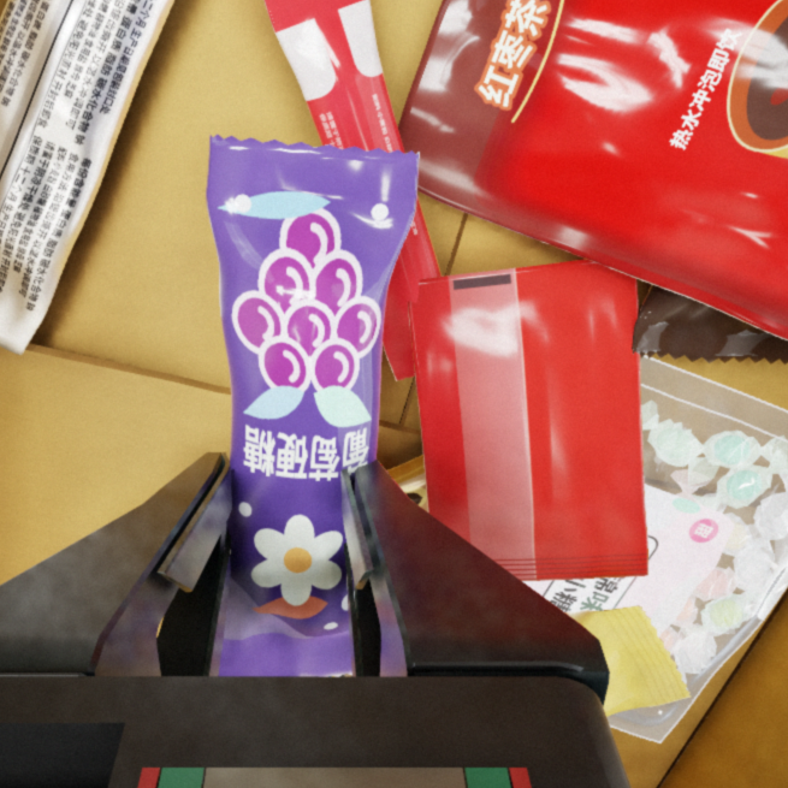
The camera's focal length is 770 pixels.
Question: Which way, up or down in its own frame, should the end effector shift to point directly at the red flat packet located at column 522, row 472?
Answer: down

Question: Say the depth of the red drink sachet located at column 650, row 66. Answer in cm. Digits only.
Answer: 15.5

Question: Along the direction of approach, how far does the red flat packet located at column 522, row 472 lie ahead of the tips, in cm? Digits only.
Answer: 2.8

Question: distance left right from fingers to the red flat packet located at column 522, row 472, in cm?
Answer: 5.5 right

